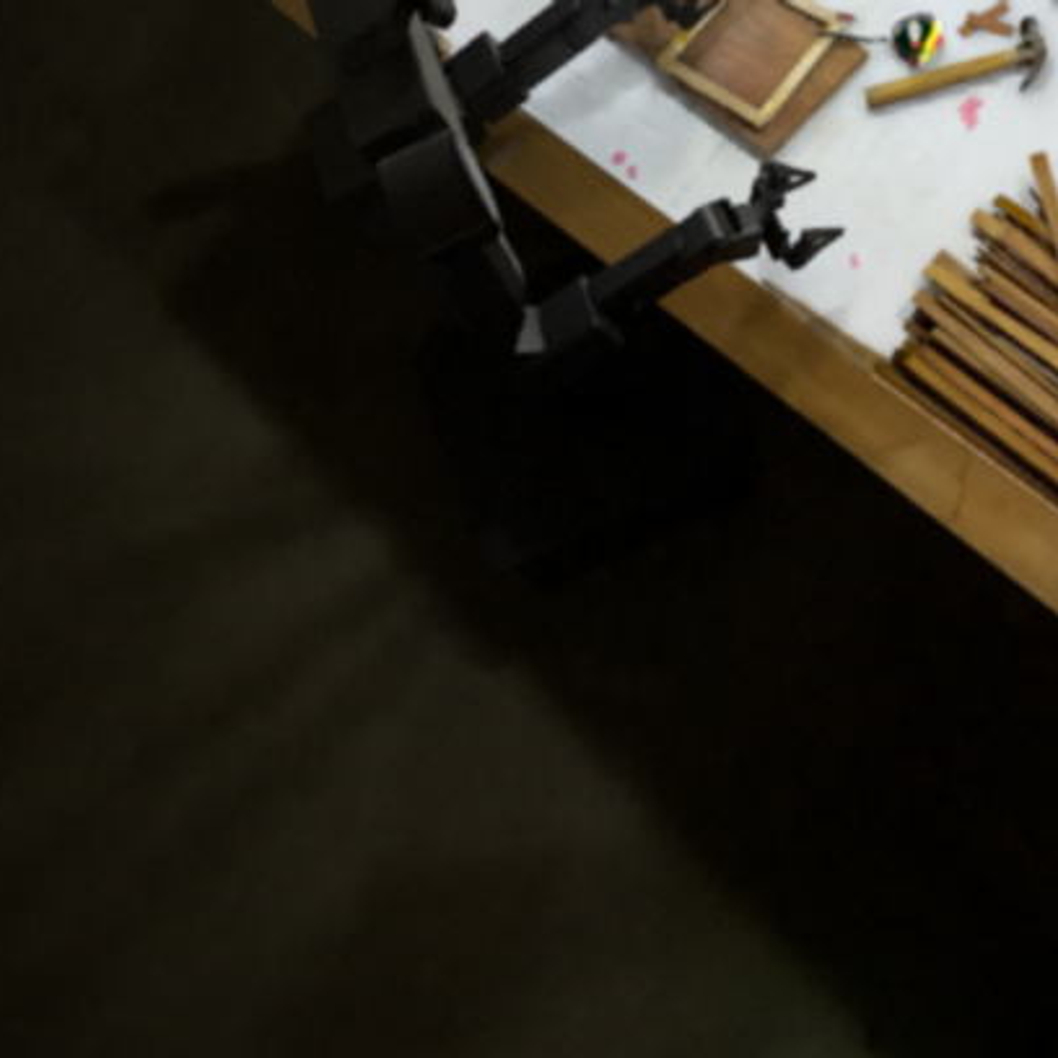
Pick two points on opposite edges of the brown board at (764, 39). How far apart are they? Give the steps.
Real size ~ 16.1 cm
Edges: (725, 90), (788, 10)
Size in the image = sqrt((788 - 725)**2 + (90 - 10)**2) = 102 px
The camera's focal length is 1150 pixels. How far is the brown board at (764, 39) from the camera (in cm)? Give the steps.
Depth = focal length * real size / size in the image = 1150 * 16.1 / 102 = 181.5 cm
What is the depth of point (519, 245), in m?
2.815
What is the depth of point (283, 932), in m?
2.577
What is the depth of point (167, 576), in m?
2.908
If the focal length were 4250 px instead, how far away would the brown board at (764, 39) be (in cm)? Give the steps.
Depth = focal length * real size / size in the image = 4250 * 16.1 / 102 = 670.8 cm
